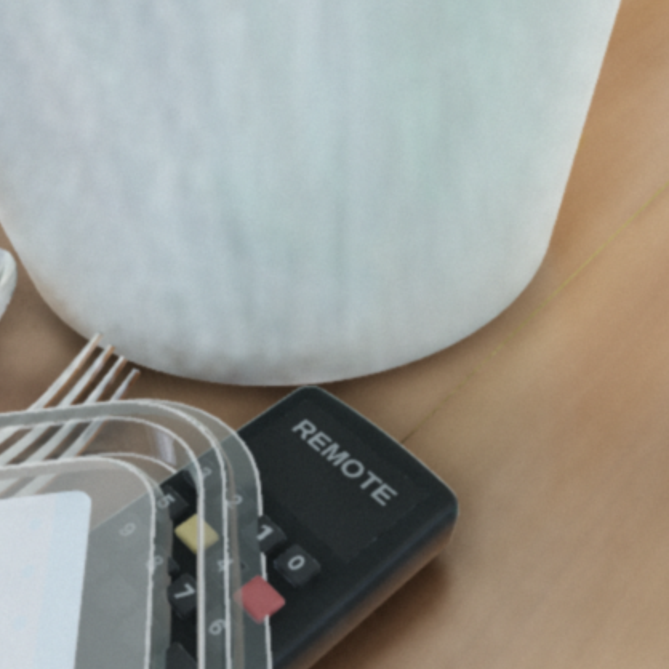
**Question:** Which lies at the greater depth: the black remote control at (311, 453) or the spot at (455, 381)?
**Answer:** spot at (455, 381)

**Question:** Okay, the spot at (549, 384) versus the spot at (232, 0): which one's closer to the camera?
**Answer:** spot at (232, 0)

**Question:** Tell me the distance from the viewpoint to the spot at (444, 514). Answer in cm. Leave out the unit.
**Answer:** 15.0

**Question:** Please determine how far apart the spot at (316, 224) and the black remote control at (311, 453) are. Answer in cm. Leave out the unit.
**Answer:** 4.4

